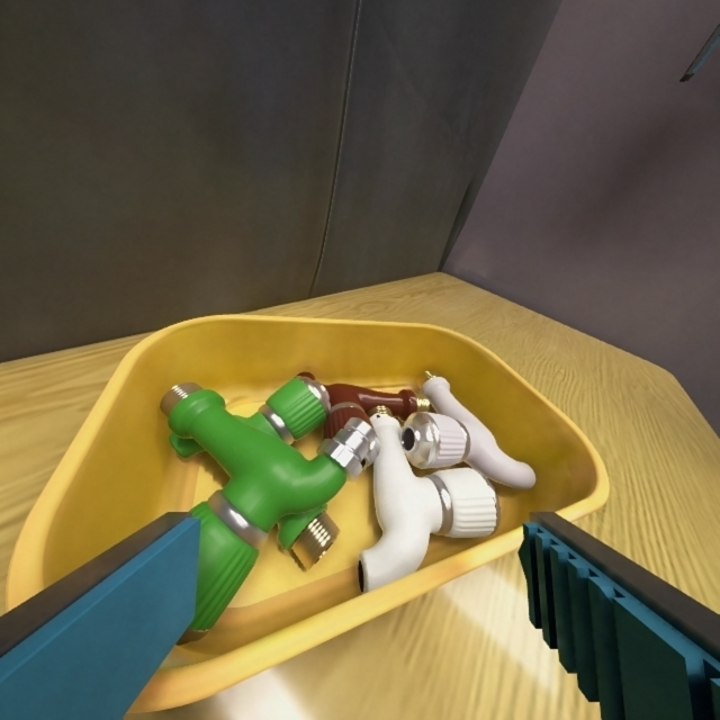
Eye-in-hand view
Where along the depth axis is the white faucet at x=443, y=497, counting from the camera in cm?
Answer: Maybe 12.8 cm.
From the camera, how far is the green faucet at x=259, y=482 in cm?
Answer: I'd say 9.8 cm.
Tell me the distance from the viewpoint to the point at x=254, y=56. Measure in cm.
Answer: 17.9 cm.
